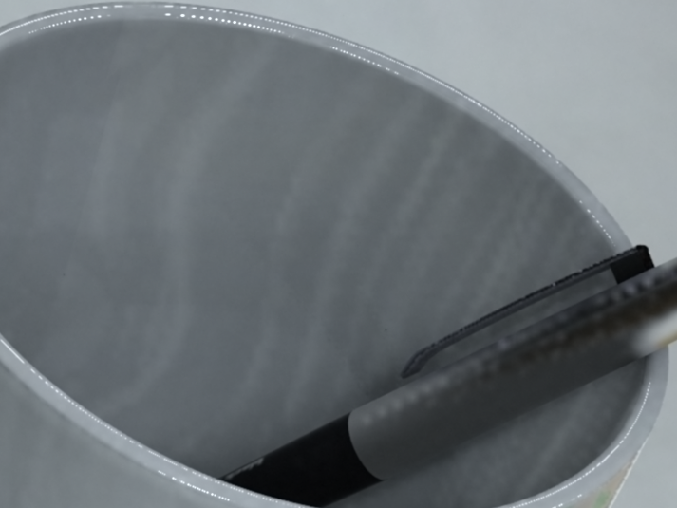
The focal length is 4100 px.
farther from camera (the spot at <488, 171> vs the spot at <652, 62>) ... The spot at <652, 62>.
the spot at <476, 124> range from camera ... 51 centimeters.
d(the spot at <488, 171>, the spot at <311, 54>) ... 3 centimeters.
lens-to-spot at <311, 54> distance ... 51 centimeters.
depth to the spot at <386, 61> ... 51 centimeters.
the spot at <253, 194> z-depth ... 52 centimeters.
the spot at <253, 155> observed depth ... 52 centimeters.
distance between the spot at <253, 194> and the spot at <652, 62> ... 20 centimeters.
